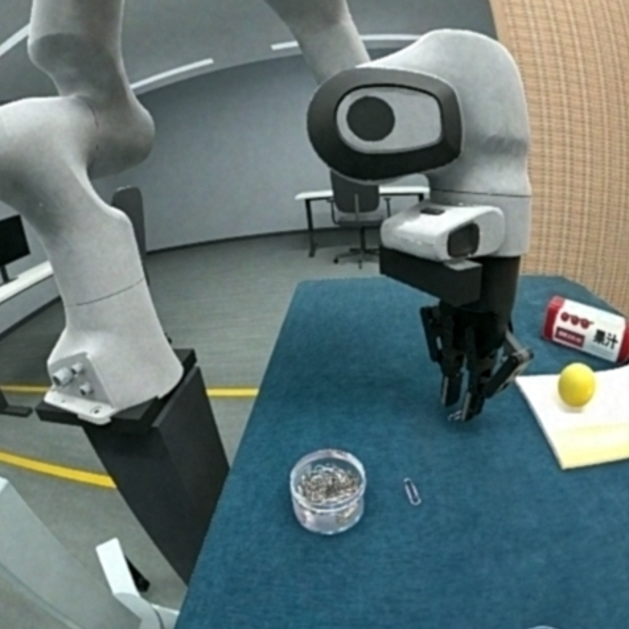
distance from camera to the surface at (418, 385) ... 41 centimetres
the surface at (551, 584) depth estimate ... 16 centimetres
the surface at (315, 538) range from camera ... 23 centimetres
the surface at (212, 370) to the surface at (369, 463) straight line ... 175 centimetres
